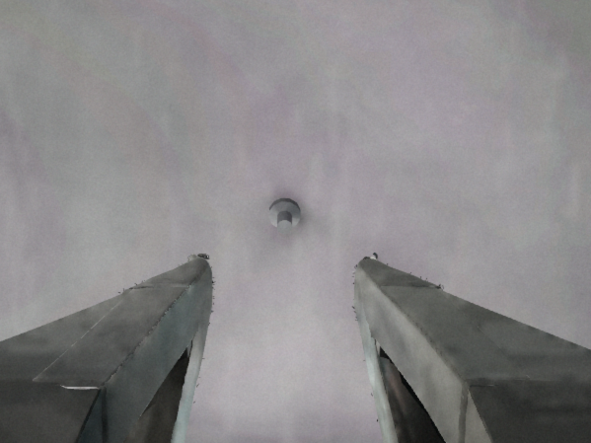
Is the gap between the camera and the flanged peg at column 280, row 219 smaller than 8 centimeters? Reply YES or NO. -> NO.
Is the gap between the camera and the point at column 347, row 83 smaller than 10 centimeters? Reply YES or NO. -> NO.
Is the gap between the camera and the point at column 108, row 241 smaller than 30 centimeters? Reply YES or NO. -> YES.
Is the gap between the camera and the point at column 194, row 206 smaller than 14 centimeters? Reply YES or NO. -> NO.
Is the gap between the camera and the point at column 309, row 227 smaller than 40 centimeters? Reply YES or NO. -> YES.
Is the gap between the camera and the point at column 134, row 12 smaller than 10 centimeters? Reply YES or NO. -> NO.
Find the depth of the point at column 560, row 290. -> 20.7 centimeters.
How much distance separates the camera from the point at column 371, row 365? -> 14.6 centimeters.
